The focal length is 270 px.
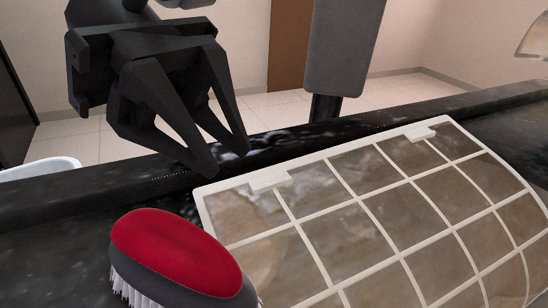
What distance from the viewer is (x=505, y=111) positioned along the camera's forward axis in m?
0.54

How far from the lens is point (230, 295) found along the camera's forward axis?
159 mm

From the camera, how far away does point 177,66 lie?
18.7 cm

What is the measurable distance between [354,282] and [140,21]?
26.1 cm

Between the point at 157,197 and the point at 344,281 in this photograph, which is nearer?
the point at 344,281

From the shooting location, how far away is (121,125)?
0.18 meters

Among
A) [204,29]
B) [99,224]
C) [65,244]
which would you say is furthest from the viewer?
[99,224]

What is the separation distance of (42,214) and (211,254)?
18.9cm

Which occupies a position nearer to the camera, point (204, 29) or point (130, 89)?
point (130, 89)

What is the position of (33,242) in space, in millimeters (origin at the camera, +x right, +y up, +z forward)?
(-209, -77, 236)

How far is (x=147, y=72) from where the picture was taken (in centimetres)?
15.4

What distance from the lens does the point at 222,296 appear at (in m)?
0.16

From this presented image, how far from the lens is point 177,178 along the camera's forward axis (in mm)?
291

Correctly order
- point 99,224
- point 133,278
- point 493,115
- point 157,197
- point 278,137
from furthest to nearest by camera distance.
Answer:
1. point 493,115
2. point 278,137
3. point 157,197
4. point 99,224
5. point 133,278

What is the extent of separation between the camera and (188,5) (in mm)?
458

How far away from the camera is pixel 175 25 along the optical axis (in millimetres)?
186

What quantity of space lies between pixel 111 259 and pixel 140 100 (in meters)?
0.12

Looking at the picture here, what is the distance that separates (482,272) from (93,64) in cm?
38.7

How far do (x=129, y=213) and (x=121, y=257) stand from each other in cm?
2.9

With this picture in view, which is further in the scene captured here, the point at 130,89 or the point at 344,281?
the point at 344,281

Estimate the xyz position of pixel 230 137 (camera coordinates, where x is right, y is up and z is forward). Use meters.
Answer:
(-0.033, 0.013, 0.207)

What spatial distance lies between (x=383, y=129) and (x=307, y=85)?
39.8 centimetres

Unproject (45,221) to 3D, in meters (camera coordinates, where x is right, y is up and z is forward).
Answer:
(-0.212, -0.063, 0.252)
